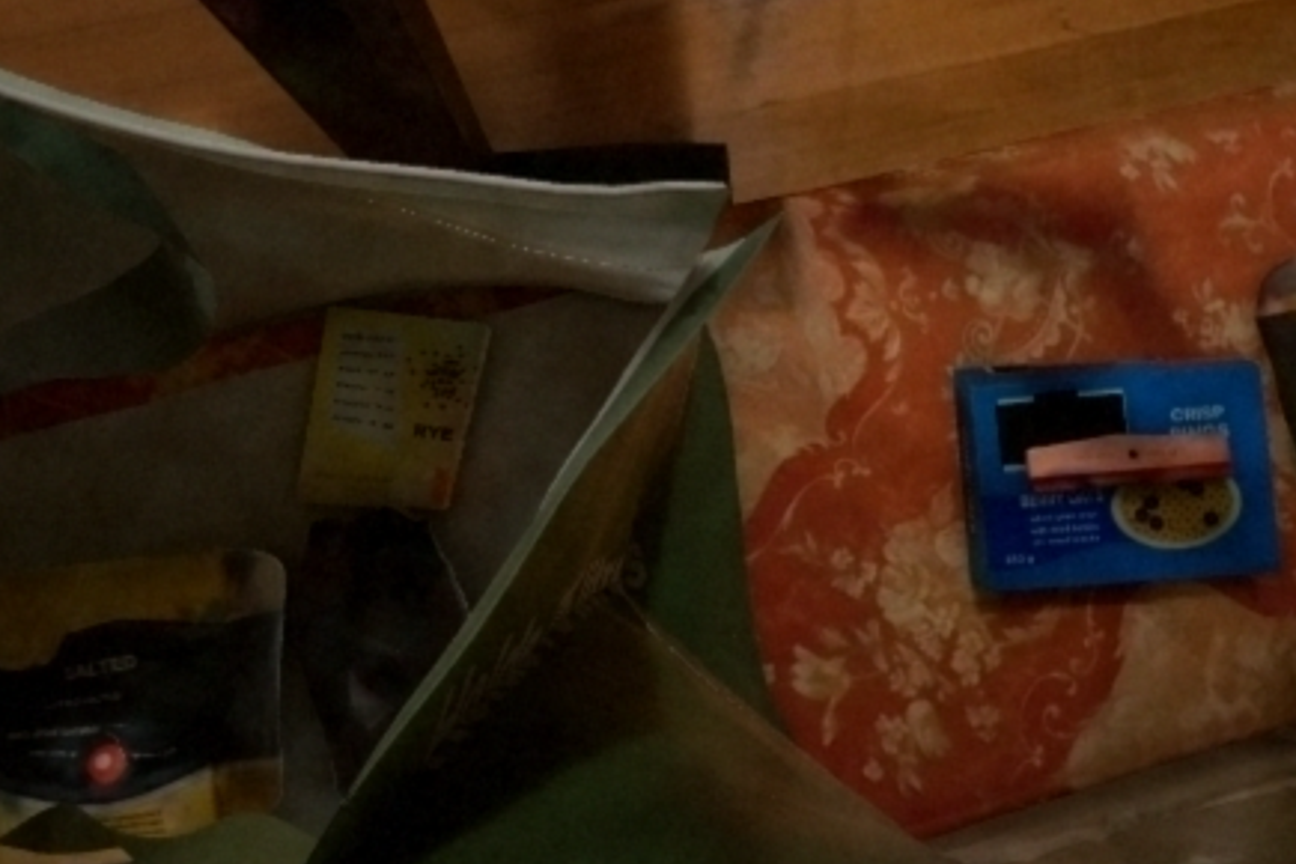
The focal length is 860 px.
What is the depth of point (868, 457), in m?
0.573
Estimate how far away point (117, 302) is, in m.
0.274
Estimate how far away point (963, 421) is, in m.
0.566
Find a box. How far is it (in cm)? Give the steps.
Location: (1094, 397)
Endpoints: (962, 480), (1268, 459)
Size in pixels = sqrt((1268 - 962)^2 + (480 - 459)^2) = 307 px
True size: about 20.0 cm
Distance from the camera = focal length * true size / size in pixels = 860 * 20.0 / 307 = 56.0 cm
